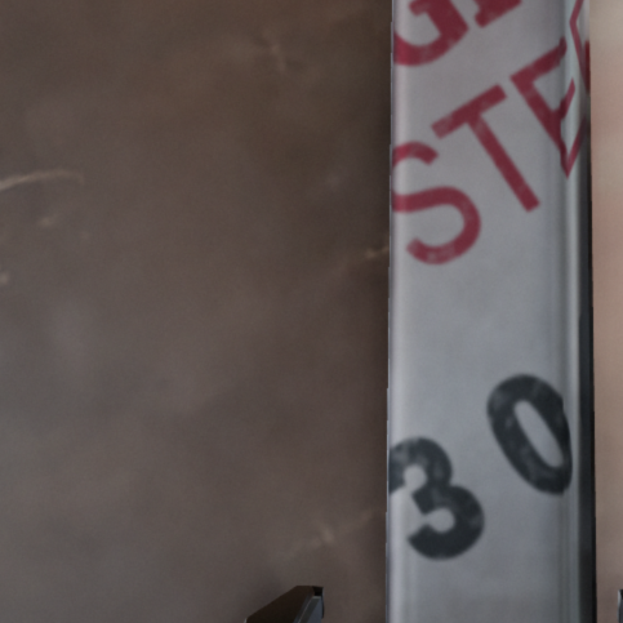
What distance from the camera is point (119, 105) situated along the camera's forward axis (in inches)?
6.77

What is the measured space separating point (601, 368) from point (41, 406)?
0.351 ft

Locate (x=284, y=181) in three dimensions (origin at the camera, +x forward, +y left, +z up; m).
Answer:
(0.170, 0.005, 0.026)

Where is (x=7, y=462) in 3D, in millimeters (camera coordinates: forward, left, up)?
(178, 56, -27)

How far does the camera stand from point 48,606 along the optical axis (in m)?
0.18

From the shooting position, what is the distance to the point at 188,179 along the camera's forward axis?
0.17m

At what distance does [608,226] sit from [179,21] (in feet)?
0.31

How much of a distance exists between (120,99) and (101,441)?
0.07m

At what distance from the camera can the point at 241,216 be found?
0.561 ft

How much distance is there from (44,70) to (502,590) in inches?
4.98

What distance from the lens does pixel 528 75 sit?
0.12 m

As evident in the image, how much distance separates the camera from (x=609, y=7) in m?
0.16

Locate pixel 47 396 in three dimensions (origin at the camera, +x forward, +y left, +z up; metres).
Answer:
(0.177, 0.049, -0.015)

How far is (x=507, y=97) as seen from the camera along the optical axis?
12.1cm

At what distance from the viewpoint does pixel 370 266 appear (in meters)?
0.17

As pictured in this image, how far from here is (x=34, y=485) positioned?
0.18 meters

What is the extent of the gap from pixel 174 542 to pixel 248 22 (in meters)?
0.10
